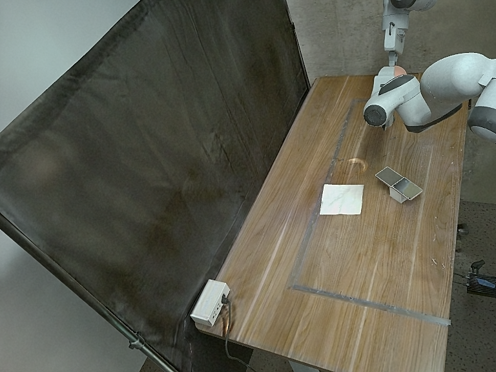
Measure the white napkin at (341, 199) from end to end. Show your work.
Real size: about 15.0 cm
Opposite edges: (321, 199), (362, 199)
Size in the image = 362 - 321 = 41 px
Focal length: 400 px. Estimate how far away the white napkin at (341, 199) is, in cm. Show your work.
Depth = focal length * real size / size in the image = 400 * 15.0 / 41 = 146.3 cm
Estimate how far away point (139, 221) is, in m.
1.002
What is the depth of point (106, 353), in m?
1.972
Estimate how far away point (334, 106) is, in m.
1.939
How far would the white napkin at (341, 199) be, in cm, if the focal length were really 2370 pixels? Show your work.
Depth = focal length * real size / size in the image = 2370 * 15.0 / 41 = 867.1 cm
